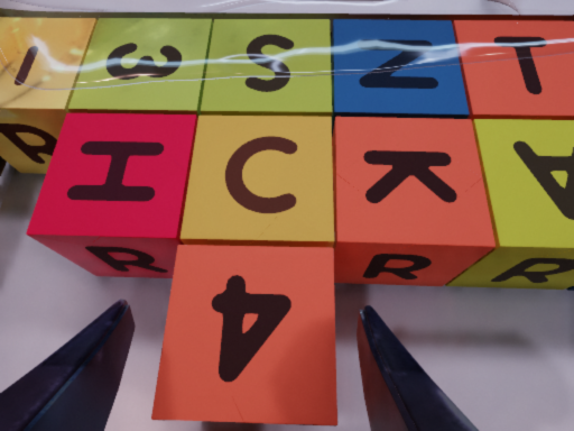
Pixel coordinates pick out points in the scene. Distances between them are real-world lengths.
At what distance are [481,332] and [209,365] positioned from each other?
0.11m

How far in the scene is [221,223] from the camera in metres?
0.13

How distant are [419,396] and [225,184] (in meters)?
0.09

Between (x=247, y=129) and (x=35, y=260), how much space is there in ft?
0.38

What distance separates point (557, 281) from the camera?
0.499 feet

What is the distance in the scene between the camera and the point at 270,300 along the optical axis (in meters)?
0.12

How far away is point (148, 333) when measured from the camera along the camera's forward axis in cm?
16.0

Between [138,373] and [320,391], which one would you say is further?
[138,373]

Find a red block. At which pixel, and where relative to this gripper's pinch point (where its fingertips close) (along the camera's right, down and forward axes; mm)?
[135,228], offset (-38, -25, 18)

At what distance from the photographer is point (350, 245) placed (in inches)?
4.90

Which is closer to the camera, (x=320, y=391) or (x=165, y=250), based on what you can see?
(x=320, y=391)

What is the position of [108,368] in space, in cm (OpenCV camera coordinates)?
(-4.2, 3.6, 9.3)

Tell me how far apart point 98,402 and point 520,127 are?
155 millimetres

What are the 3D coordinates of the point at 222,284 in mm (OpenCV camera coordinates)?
(-19, 21, 117)

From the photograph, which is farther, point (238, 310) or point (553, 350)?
point (553, 350)

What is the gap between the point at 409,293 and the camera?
16.5cm

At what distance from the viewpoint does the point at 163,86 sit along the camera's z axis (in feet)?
0.49

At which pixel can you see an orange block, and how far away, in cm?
(227, 312), 11.4 cm

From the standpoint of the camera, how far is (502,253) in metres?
0.13
